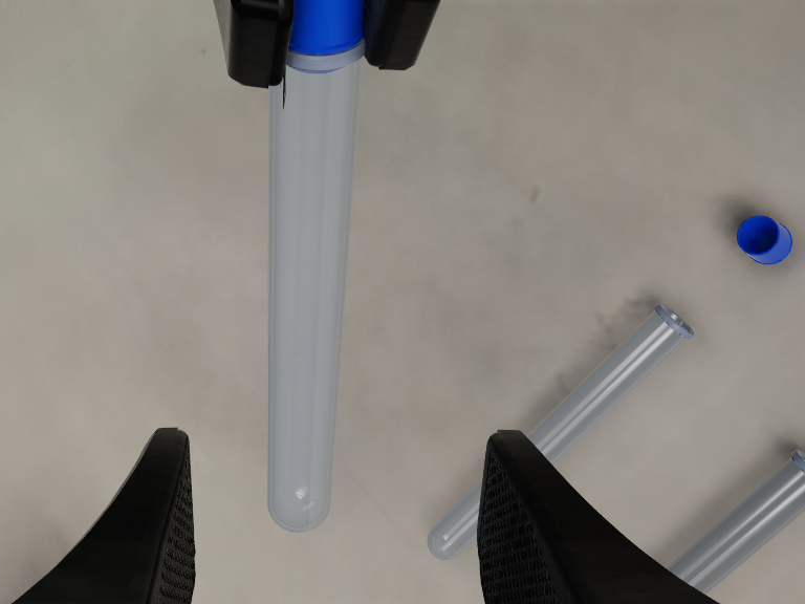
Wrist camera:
### To aim at the blue capped tube at column 309, row 333, where should the TCP go, across and up or down? I need it in cm. Just the number. Count left and up as positive.
(0.4, 1.9)

### Where is point column 690, row 284 left-right relative to the gripper fingers, and how far? I need it in cm. Just the number. Use signs: + is left.
-11.9

### Under 10 centimeters from my fingertips to point column 196, row 332?
no

### Point column 375, row 567 sits on which side of the fingers, left or right?
right

### Teleop check: in the wrist view, should I jog up or down to line up with point column 375, row 567, and how far? I need it in cm. Just the number. Positive means up.
-16.3

### How far off is the blue capped tube at column 309, row 333 from whoever took this picture? I need it in cm. Just the number.
17.8

